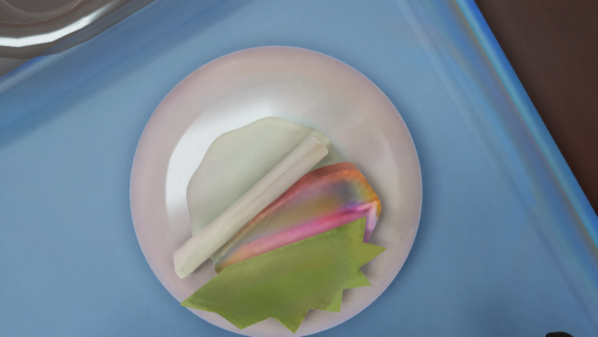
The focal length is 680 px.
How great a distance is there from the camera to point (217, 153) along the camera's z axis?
0.477ft

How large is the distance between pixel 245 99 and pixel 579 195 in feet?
0.29

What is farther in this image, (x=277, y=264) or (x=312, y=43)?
(x=312, y=43)

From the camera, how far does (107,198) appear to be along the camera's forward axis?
18.4cm

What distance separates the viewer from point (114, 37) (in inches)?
6.77

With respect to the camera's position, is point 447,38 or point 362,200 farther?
point 447,38

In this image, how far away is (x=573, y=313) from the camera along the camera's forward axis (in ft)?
0.61

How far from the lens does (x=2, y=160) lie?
0.601ft

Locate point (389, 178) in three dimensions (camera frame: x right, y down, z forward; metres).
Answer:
(0.020, 0.002, 0.148)

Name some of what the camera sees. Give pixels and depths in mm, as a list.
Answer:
- pink cupcake [286, 172]: 136 mm

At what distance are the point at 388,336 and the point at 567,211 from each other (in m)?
0.06

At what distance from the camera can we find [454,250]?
186 mm

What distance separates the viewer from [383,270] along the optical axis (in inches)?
5.91

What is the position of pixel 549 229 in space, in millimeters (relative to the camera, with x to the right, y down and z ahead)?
(68, 16, 184)

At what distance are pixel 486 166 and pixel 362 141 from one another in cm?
5.4

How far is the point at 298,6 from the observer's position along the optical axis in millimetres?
184

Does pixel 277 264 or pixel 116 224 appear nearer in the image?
pixel 277 264
